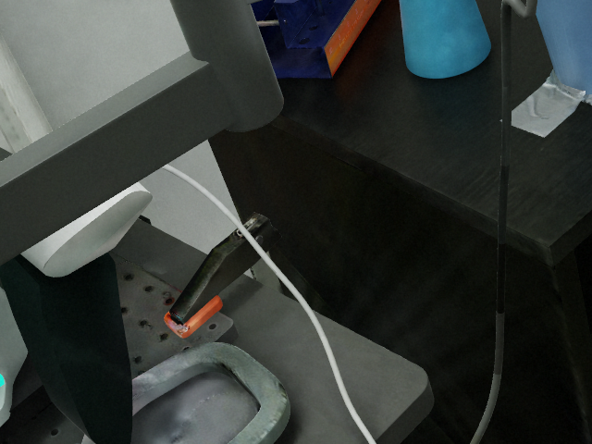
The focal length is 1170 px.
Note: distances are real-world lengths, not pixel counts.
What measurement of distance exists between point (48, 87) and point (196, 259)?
121.6cm

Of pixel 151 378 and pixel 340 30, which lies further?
pixel 340 30

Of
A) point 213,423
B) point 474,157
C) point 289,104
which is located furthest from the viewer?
point 289,104

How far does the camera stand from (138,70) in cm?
216.2

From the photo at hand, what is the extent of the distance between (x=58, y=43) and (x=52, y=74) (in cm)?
5.6

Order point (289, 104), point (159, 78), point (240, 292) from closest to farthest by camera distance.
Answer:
point (159, 78) → point (240, 292) → point (289, 104)

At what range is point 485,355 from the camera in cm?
102.0

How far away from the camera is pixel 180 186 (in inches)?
91.27

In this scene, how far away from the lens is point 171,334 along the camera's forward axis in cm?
83.8

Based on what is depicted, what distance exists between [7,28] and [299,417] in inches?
53.74

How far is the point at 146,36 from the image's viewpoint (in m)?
2.150

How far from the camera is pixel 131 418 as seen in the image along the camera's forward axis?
0.753 meters

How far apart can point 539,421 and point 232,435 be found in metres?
0.361

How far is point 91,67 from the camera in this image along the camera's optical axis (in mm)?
2092

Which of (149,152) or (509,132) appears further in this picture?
(509,132)

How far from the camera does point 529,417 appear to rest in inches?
40.38

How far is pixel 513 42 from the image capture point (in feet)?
3.401

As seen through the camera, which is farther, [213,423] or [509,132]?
[213,423]

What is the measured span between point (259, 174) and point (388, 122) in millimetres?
221

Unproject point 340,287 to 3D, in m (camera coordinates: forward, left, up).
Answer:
(1.189, -0.045, -0.066)

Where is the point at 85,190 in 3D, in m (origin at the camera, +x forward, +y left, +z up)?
(0.468, 0.084, 0.013)

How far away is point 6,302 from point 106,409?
130mm

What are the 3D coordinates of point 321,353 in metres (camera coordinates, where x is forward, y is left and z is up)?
(0.801, -0.017, -0.090)
